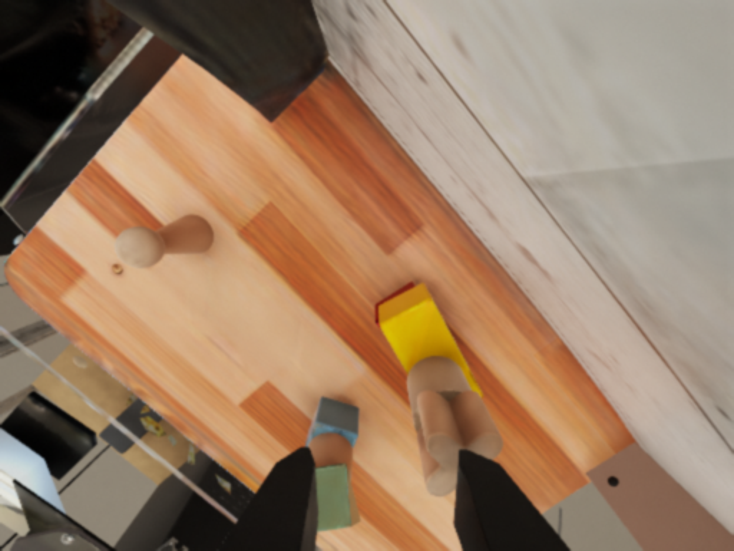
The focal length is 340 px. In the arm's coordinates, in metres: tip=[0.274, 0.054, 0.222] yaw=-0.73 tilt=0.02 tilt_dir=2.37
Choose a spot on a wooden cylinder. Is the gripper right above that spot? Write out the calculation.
Wooden cylinder: at (430, 372)
Where the gripper would land: (379, 320)
Error right in the image ~ 0.021 m
Error up in the image ~ 0.004 m
Image right, in the arm's axes = (cos(yaw), sin(yaw)) = (cos(-0.73), sin(-0.73)) = (0.745, -0.667)
Image up, in the arm's axes = (-sin(yaw), cos(yaw)) = (0.667, 0.745)
Move = error right * image right + error up * image up = 0.021 * (0.745, -0.667) + 0.004 * (0.667, 0.745) = (0.018, -0.011) m
New position = tip + move = (0.274, 0.054) + (0.018, -0.011) = (0.292, 0.043) m
Distance to move = sqrt(0.018**2 + (-0.011)**2) = 0.021 m
Lined up (within 0.02 m)? 0.021 >= 0.02, so no
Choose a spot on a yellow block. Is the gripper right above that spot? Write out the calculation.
Yellow block: at (419, 327)
Where the gripper would land: (379, 320)
Error right in the image ~ 0.017 m
Error up in the image ~ 0.020 m (as if seen from straight overhead; perspective puts the point's pixel below the landing spot)
Image right, in the arm's axes = (cos(yaw), sin(yaw)) = (cos(-0.73), sin(-0.73)) = (0.745, -0.667)
Image up, in the arm's axes = (-sin(yaw), cos(yaw)) = (0.667, 0.745)
Move = error right * image right + error up * image up = 0.017 * (0.745, -0.667) + 0.020 * (0.667, 0.745) = (0.026, 0.004) m
New position = tip + move = (0.274, 0.054) + (0.026, 0.004) = (0.300, 0.058) m
Distance to move = sqrt(0.026**2 + 0.004**2) = 0.026 m
Lined up (within 0.02 m)? 0.026 >= 0.02, so no
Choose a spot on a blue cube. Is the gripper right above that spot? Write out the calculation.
Blue cube: at (347, 418)
Where the gripper would land: (379, 320)
Error right in the image ~ -0.020 m
Error up in the image ~ -0.063 m
Image right, in the arm's axes = (cos(yaw), sin(yaw)) = (cos(-0.73), sin(-0.73)) = (0.745, -0.667)
Image up, in the arm's axes = (-sin(yaw), cos(yaw)) = (0.667, 0.745)
Move = error right * image right + error up * image up = -0.020 * (0.745, -0.667) + (-0.063) * (0.667, 0.745) = (-0.057, -0.034) m
New position = tip + move = (0.274, 0.054) + (-0.057, -0.034) = (0.217, 0.020) m
Distance to move = sqrt((-0.057)**2 + (-0.034)**2) = 0.066 m
Lined up (within 0.02 m)? 0.066 >= 0.02, so no
